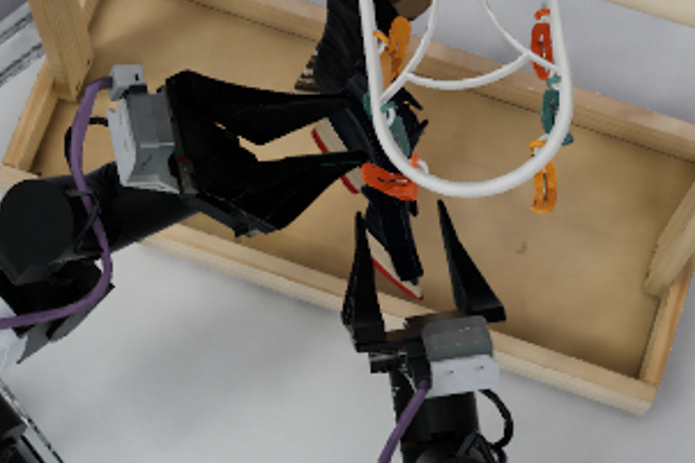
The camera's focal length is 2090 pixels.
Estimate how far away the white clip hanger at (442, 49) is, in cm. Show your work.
Actual size ≈ 12.6 cm
Edges: (366, 54), (565, 42)
Size in the image = sqrt((565 - 366)^2 + (54 - 42)^2) = 199 px
Distance = focal length * actual size / size in the image = 2090 * 12.6 / 199 = 132.3 cm
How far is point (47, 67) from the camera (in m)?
1.788
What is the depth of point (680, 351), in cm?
173.6
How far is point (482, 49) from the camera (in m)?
1.829
